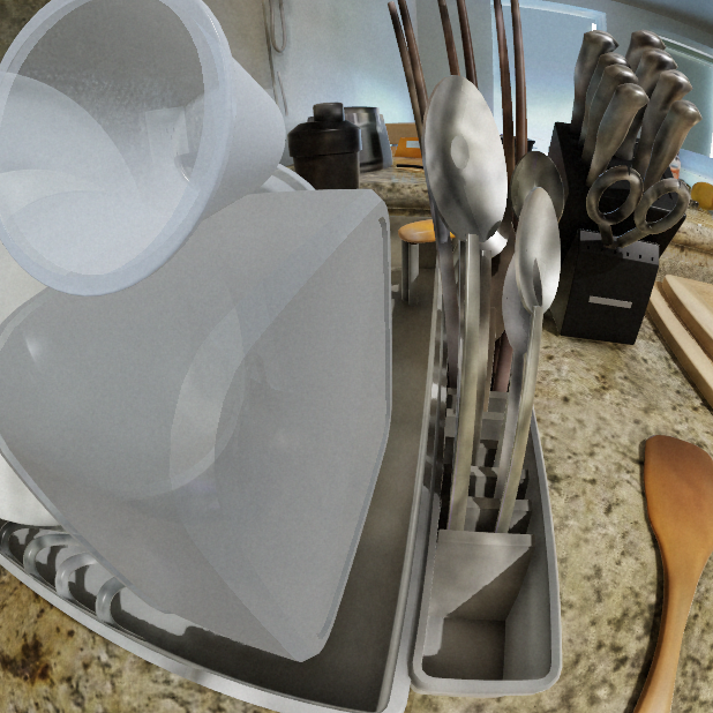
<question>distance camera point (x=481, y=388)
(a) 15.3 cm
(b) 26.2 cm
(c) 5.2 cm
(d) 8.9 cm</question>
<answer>(a)</answer>
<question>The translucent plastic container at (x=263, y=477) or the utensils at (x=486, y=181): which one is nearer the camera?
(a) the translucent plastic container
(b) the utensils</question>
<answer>(a)</answer>
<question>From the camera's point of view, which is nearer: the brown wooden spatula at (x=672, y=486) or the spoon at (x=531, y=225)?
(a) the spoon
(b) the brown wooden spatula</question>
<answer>(a)</answer>
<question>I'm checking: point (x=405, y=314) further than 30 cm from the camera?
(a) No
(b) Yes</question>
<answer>(b)</answer>
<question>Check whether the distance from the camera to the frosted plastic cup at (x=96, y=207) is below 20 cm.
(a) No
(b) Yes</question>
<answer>(b)</answer>
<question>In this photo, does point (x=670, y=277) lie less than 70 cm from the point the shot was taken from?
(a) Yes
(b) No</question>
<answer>(a)</answer>
